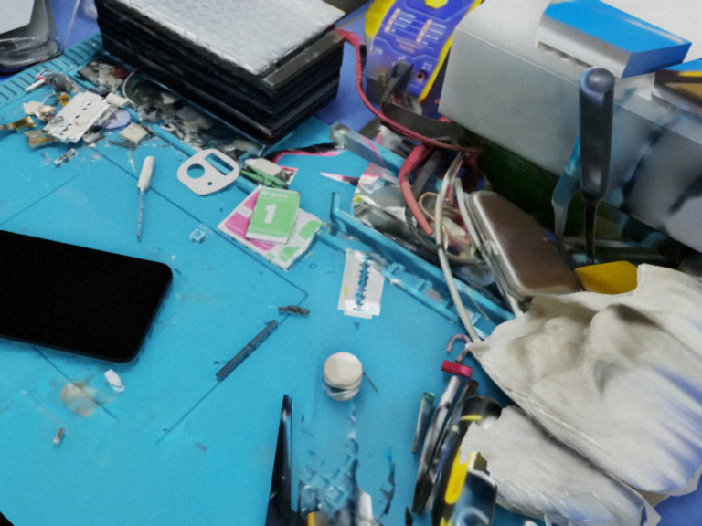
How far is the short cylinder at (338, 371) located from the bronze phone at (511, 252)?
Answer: roughly 4.5 inches
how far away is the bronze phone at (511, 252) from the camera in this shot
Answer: Approximately 14.7 inches.
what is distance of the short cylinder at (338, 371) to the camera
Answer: Somewhere near 12.9 inches.
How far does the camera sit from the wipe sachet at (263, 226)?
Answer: 15.6 inches.
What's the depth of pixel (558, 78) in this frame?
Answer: 13.4 inches or so.
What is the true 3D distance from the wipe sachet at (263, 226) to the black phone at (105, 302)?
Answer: About 3.7 inches apart.
